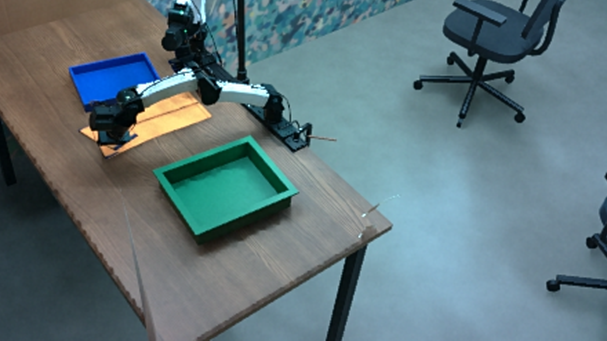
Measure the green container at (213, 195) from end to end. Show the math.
Actual size ≈ 36.3 cm
Edges: (173, 208), (275, 165)
Size in the image = √((275 − 173)² + (208 − 165)²) = 111 px
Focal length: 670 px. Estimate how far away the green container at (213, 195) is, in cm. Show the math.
Distance from the camera = focal length × actual size / size in the image = 670 × 36.3 / 111 = 219.1 cm
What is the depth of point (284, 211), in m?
2.117
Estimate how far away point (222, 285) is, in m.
1.893
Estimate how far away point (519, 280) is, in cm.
292.9
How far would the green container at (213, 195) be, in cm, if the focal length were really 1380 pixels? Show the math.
Distance from the camera = focal length × actual size / size in the image = 1380 × 36.3 / 111 = 451.3 cm
